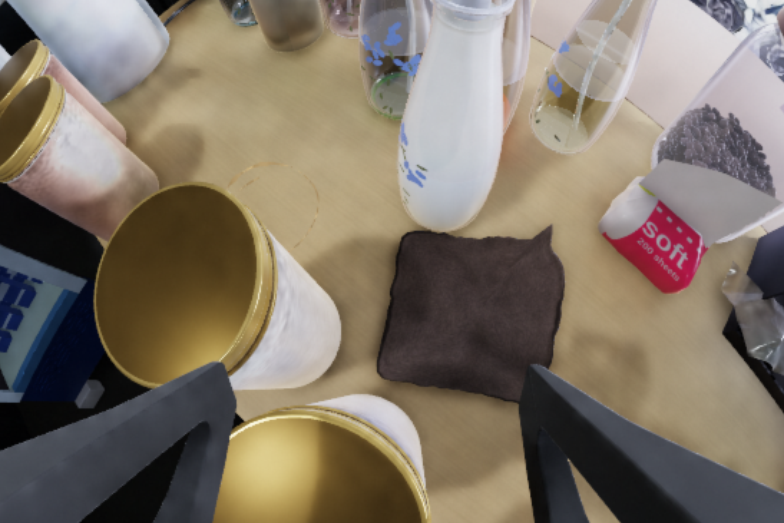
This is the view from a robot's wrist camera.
**What lateral offset separates the white pump bottle at (456,83) from the gripper's fingertips? Round it. Tell me briefly.**
For the white pump bottle at (456,83): 3cm right.

**What lateral offset separates the dark brown cloth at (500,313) from the gripper's fingertips? Round it. Tell me briefly.**
For the dark brown cloth: 8cm right.

**What lateral offset separates pixel (660,344) from the gripper's fingertips? Round it. Tell me briefly.**
For pixel (660,344): 23cm right.

**What lateral offset separates pixel (169,313) from the gripper's fingertips? Round it. Tell me briefly.**
For pixel (169,313): 8cm left.

**What lateral offset separates pixel (89,136) from the gripper's fingertips? Round it. Tell me briefly.**
For pixel (89,136): 24cm left.

**Depth of the dark brown cloth from the viewer? Round it. Tell me briefly.**
Around 30cm.

**Range to pixel (169,313)? Round it. Answer in a sentence.**
It's roughly 13cm from the lens.

